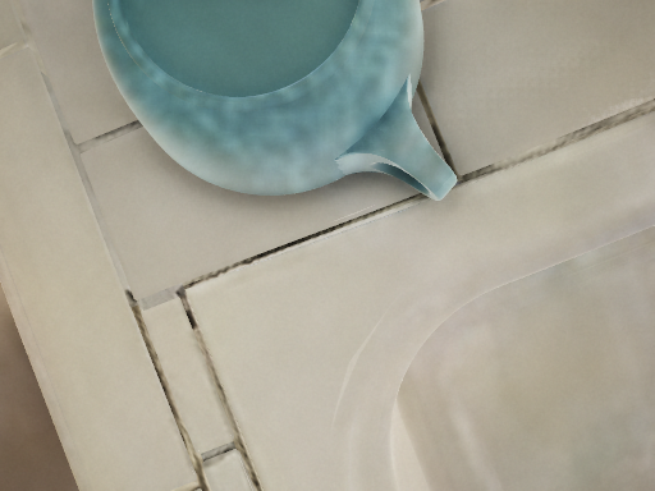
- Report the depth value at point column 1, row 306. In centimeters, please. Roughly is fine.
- 118 centimeters
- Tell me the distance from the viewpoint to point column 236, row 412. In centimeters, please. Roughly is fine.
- 24 centimeters
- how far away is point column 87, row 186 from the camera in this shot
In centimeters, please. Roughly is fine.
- 24 centimeters
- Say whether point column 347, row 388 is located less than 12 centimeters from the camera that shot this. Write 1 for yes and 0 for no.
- 0
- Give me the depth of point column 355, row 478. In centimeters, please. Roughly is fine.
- 24 centimeters
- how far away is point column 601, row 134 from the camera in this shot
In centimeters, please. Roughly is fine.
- 23 centimeters
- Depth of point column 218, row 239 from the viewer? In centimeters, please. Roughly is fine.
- 24 centimeters
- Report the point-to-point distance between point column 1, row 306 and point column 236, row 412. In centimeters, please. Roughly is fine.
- 107 centimeters
